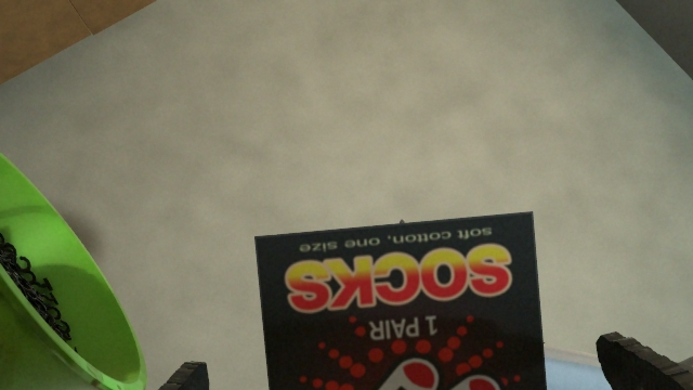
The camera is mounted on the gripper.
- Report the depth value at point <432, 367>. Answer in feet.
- 0.4 feet
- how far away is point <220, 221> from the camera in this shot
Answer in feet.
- 6.7 feet
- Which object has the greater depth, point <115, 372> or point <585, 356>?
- Point <115, 372>
